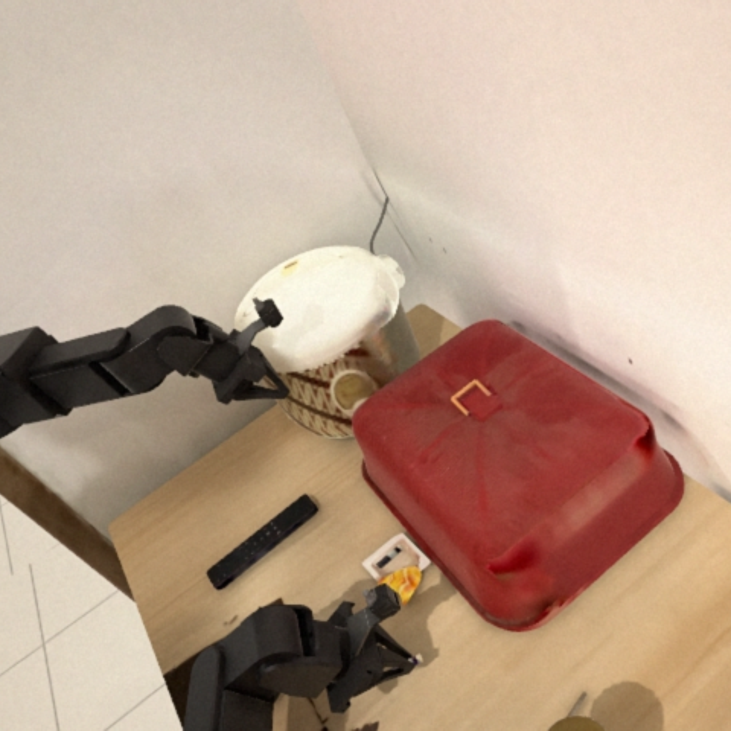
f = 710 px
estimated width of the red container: 34.1cm
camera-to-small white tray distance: 96.0cm
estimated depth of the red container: 95.5cm
